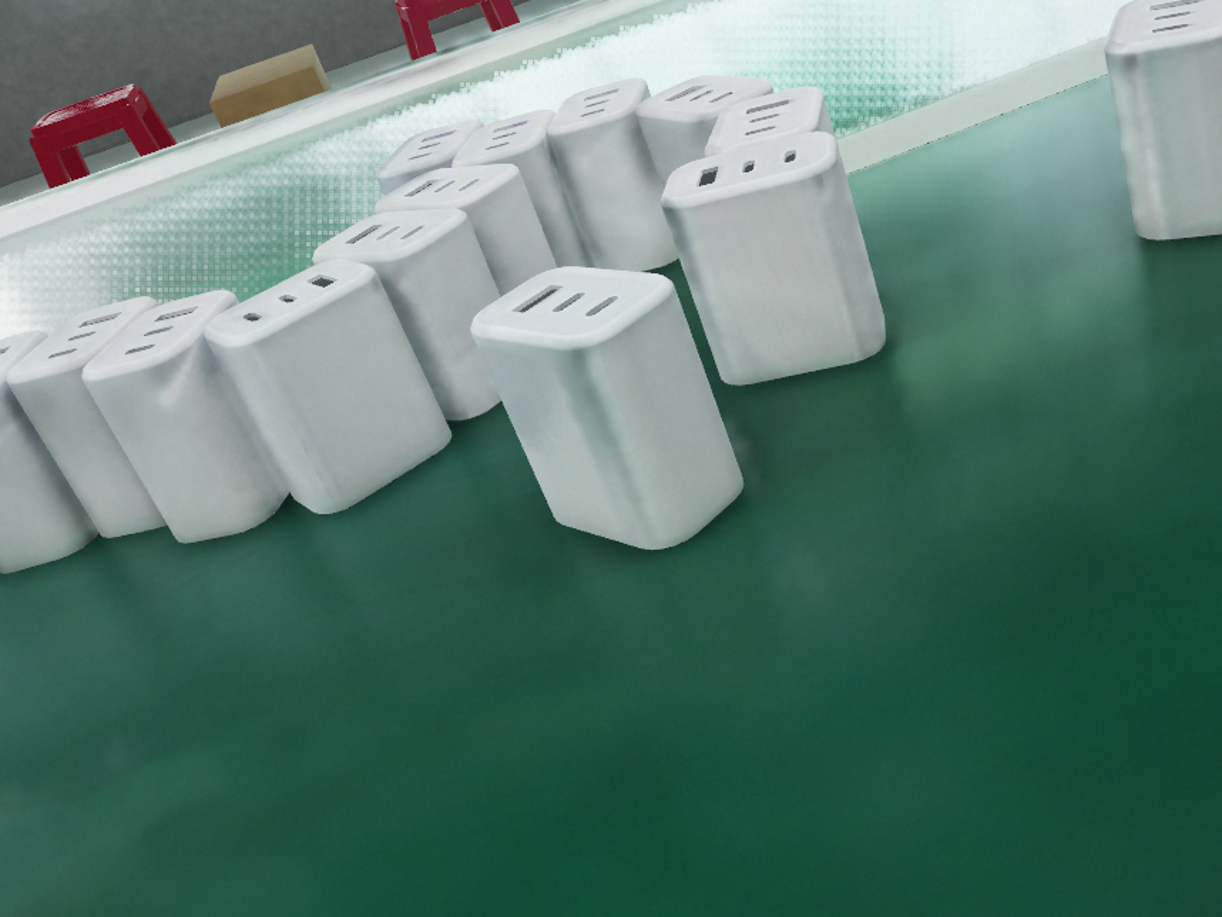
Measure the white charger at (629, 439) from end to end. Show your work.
True size ~ 6.6 cm
Edge pixels: (554, 269), (677, 545)
Size in the image = sqrt((677 - 554)**2 + (545 - 269)**2) = 302 px
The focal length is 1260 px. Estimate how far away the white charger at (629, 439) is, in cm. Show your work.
Depth = focal length * true size / size in the image = 1260 * 6.6 / 302 = 27.5 cm
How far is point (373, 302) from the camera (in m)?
0.317
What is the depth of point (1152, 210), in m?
0.320
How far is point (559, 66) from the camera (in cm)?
73.7
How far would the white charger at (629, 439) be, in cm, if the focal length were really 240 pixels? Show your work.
Depth = focal length * true size / size in the image = 240 * 6.6 / 302 = 5.2 cm
